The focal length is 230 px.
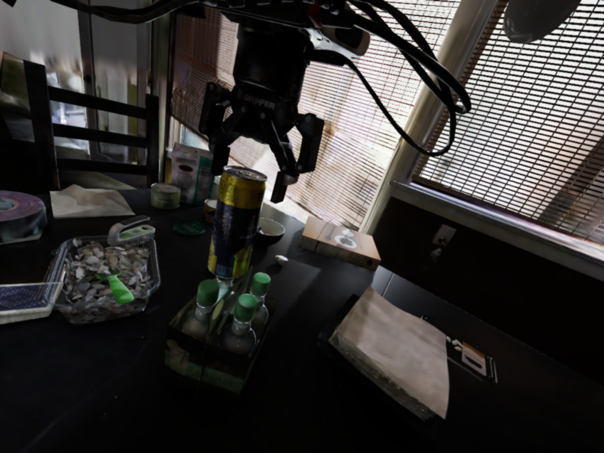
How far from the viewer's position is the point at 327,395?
0.38 m

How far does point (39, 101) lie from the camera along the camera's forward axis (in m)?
0.83

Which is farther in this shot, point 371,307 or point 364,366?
point 371,307

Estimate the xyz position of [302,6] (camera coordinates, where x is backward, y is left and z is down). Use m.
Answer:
(-0.132, -0.001, -0.127)

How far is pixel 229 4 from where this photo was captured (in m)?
0.10

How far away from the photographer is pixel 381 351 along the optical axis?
379 millimetres

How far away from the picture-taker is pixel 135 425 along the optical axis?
0.908 ft

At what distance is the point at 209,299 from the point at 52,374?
23.3cm

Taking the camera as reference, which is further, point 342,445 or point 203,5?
point 342,445

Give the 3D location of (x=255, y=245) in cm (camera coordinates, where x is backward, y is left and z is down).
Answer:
(-72.0, 14.8, 6.0)

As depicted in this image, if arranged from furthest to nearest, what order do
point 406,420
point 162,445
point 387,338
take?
1. point 387,338
2. point 406,420
3. point 162,445

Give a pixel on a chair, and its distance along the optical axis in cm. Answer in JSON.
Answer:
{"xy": [48, 131], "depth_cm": 86.8}

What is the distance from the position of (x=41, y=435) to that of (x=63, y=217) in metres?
0.51

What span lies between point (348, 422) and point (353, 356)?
9.0 centimetres

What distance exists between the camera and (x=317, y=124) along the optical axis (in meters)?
0.23

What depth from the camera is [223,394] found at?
1.021 ft

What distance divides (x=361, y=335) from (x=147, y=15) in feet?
1.52

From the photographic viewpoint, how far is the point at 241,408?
1.065 feet
